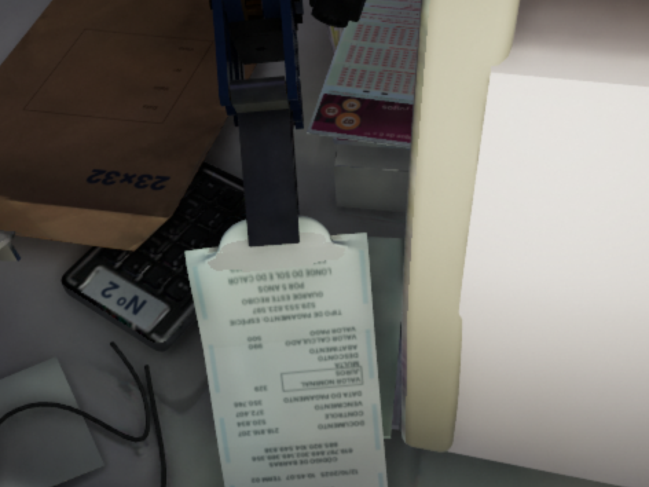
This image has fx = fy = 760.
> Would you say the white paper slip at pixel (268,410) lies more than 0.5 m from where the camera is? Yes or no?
No.
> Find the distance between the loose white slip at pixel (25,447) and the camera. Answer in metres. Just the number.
0.441
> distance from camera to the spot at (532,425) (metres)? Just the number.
0.342
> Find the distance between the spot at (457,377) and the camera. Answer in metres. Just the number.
0.320
